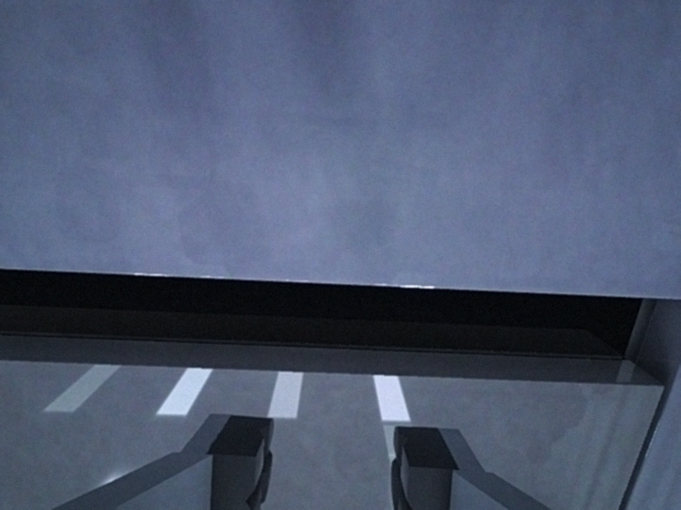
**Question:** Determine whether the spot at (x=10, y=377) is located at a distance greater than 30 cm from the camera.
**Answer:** no

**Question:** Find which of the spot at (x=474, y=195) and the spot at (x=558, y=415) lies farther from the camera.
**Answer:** spot at (x=558, y=415)

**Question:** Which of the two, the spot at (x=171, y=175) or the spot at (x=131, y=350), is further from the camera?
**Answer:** spot at (x=131, y=350)

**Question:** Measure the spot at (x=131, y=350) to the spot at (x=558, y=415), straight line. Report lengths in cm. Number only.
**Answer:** 18.0

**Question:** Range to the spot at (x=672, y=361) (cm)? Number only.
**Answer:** 13.6

